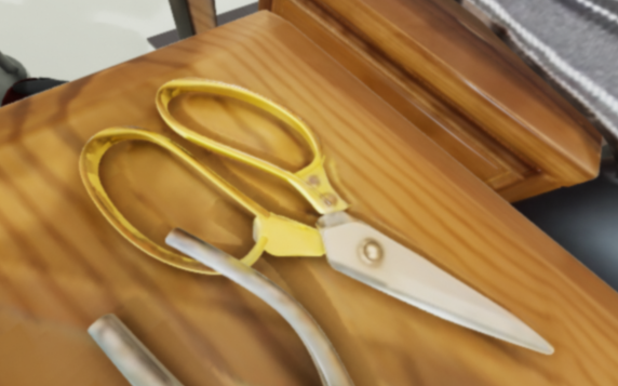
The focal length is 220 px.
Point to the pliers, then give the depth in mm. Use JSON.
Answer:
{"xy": [313, 338], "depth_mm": 79}

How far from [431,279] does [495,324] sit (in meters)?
0.037

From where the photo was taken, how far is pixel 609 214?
216 mm

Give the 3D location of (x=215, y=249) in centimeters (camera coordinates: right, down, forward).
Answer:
(-3.4, 1.9, 7.5)

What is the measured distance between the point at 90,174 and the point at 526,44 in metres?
0.308

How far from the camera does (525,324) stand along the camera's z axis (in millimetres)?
118

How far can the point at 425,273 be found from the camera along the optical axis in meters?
0.109

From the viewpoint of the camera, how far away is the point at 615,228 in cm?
21.0

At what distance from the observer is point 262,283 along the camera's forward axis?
0.252ft

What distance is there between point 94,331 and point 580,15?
13.28 inches

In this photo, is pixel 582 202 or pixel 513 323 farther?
pixel 582 202

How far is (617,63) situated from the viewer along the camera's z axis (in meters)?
0.173

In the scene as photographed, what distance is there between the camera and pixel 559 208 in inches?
9.63

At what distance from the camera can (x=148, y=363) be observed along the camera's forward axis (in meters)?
0.067

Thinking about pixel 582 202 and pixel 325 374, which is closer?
pixel 325 374

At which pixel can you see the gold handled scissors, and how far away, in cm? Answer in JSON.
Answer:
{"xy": [474, 311], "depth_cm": 11.1}

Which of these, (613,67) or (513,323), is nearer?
(513,323)

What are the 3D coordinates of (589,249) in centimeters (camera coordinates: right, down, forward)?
(25.2, 5.0, 22.1)
